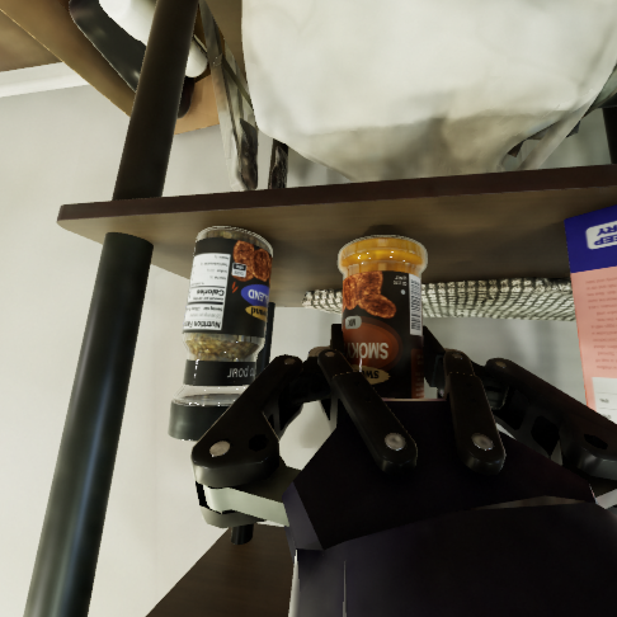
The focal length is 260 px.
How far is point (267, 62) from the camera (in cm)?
28.7
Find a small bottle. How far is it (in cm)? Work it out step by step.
Position in the image: (226, 286)
Edge pixels: (213, 406), (238, 228)
Size in pixels = √((238 - 213)² + (406 - 228)²) = 180 px
Actual size ≈ 11.0 cm
Depth = focal length · actual size / size in pixels = 260 · 11.0 / 180 = 15.9 cm
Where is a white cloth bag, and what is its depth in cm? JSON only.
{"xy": [400, 18], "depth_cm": 24.7}
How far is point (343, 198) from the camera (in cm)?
13.9
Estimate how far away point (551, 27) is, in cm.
23.2
